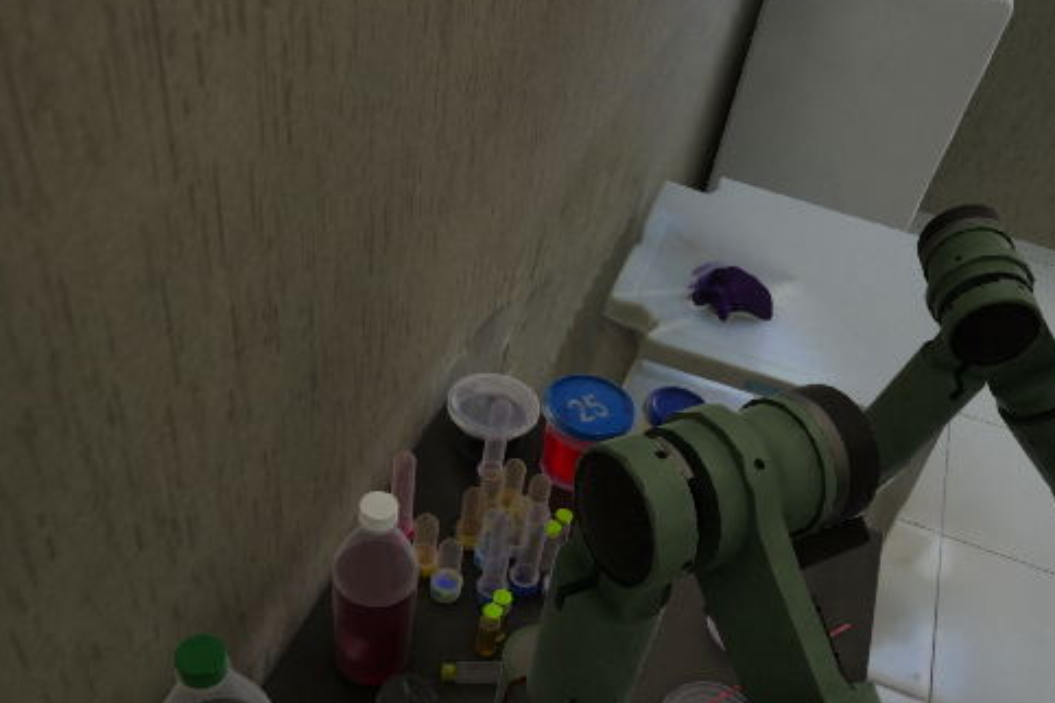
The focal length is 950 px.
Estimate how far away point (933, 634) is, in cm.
215.6
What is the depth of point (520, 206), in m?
1.166
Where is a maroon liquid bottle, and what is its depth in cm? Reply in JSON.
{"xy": [389, 588], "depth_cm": 74.9}
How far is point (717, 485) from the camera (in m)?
0.327
